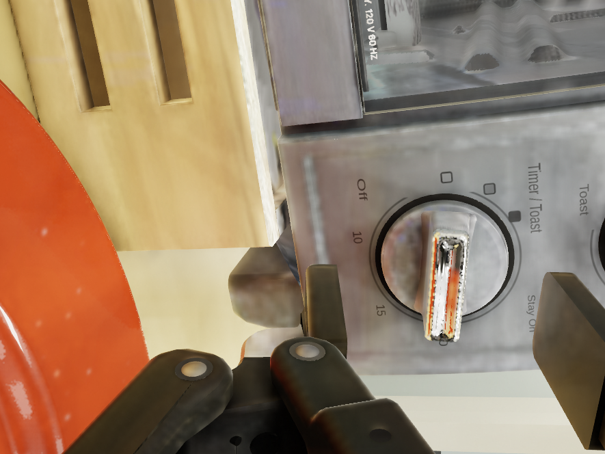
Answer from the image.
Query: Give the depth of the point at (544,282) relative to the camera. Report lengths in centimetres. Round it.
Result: ~17 cm
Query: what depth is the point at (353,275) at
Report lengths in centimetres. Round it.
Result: ~22 cm
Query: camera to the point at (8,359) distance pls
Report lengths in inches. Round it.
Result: ~7 in
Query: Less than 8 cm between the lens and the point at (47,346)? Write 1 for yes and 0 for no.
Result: 0
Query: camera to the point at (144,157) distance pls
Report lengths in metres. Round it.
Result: ~0.21 m
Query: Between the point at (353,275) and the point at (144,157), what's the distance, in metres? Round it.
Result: ~0.07 m
